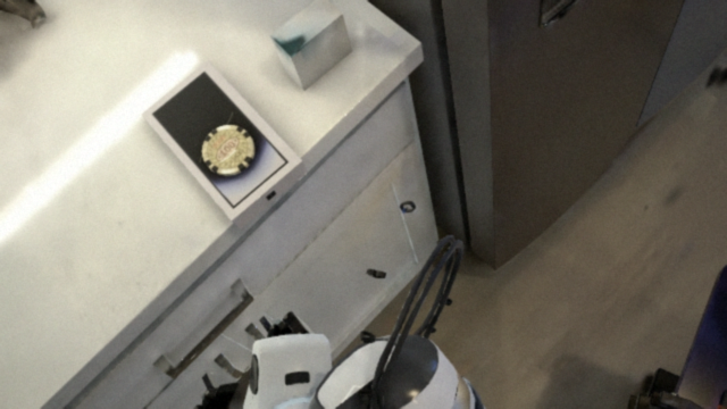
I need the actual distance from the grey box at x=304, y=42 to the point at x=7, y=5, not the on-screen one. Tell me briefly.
approx 438 mm

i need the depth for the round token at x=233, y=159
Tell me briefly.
It's 798 mm away.

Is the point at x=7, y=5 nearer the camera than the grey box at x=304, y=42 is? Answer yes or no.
no

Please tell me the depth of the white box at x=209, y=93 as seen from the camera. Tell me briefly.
Roughly 840 mm from the viewpoint.

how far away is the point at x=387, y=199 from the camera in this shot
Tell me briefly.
1184 mm or so.

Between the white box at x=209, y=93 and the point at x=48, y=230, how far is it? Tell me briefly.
My estimate is 238 mm.

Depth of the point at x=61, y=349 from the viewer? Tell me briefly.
I'd estimate 792 mm.

